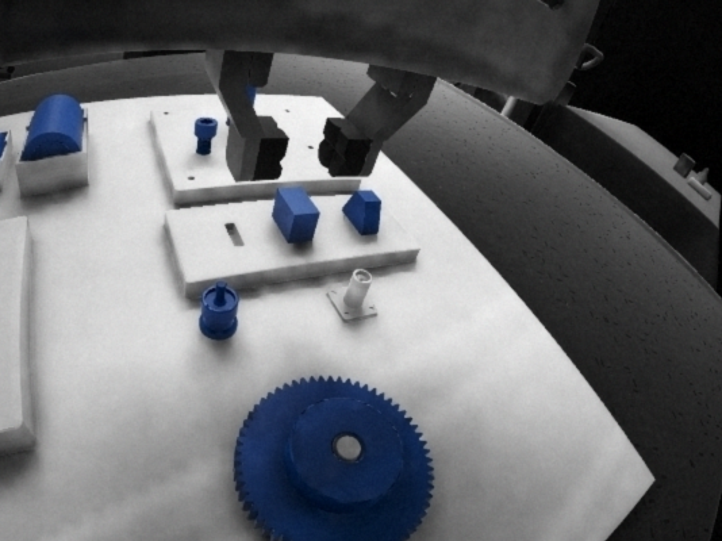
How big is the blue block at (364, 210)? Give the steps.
True span ≈ 2.1 cm
Endpoints: (352, 194), (378, 228)
Span in the image = √((378 − 352)² + (228 − 194)²) = 43 px
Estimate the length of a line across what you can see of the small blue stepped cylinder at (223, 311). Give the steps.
True span ≈ 1.3 cm
Endpoints: (201, 310), (237, 312)
Span in the image = √((237 − 201)² + (312 − 310)²) = 36 px
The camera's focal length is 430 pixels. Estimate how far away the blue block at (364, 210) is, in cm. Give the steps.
Depth = focal length × true span ÷ span in the image = 430 × 2.1 ÷ 43 = 21.0 cm
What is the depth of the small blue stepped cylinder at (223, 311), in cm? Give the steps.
Depth = focal length × true span ÷ span in the image = 430 × 1.3 ÷ 36 = 15.5 cm
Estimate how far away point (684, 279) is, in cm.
36.2
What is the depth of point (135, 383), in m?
0.13
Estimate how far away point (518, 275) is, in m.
0.25
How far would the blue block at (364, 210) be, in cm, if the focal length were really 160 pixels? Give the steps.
Depth = focal length × true span ÷ span in the image = 160 × 2.1 ÷ 43 = 7.8 cm
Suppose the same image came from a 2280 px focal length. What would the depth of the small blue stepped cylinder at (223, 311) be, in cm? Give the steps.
Depth = focal length × true span ÷ span in the image = 2280 × 1.3 ÷ 36 = 82.3 cm
